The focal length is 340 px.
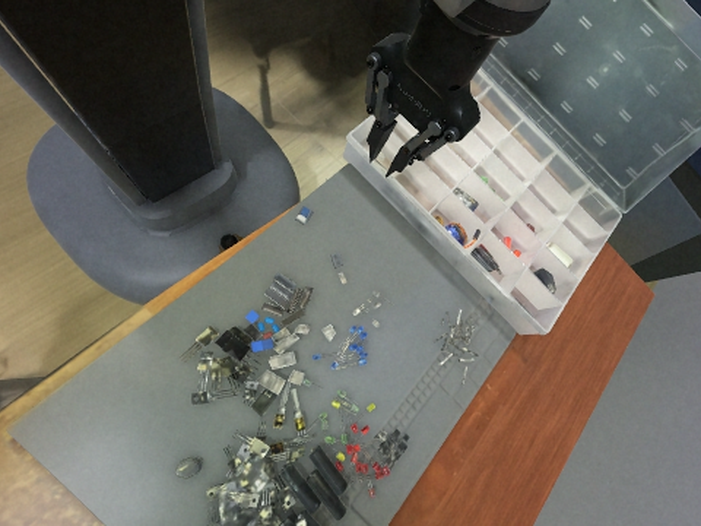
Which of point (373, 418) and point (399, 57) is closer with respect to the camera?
point (399, 57)

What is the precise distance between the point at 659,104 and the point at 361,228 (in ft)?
1.470

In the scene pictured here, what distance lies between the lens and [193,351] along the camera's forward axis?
0.341m

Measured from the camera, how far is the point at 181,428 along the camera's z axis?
0.323 m

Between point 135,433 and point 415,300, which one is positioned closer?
point 135,433

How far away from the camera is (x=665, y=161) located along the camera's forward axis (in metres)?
0.443

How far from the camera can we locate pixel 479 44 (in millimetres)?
189

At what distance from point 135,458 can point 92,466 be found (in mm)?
31

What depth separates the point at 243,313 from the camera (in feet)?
1.176

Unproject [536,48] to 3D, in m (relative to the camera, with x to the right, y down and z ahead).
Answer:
(0.260, -0.299, 0.460)

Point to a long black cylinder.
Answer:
[319, 482]

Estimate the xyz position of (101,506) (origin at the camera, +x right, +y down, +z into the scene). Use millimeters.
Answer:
(-204, 200, 298)

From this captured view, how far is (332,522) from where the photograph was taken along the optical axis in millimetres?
325

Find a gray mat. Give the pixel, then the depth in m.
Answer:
(121, 474), 0.306 m

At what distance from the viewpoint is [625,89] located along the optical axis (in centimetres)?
44.5

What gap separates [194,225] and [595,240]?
2.628 ft

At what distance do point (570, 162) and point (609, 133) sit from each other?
0.073 meters

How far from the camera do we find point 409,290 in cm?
40.1

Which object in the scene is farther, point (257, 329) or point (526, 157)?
point (526, 157)
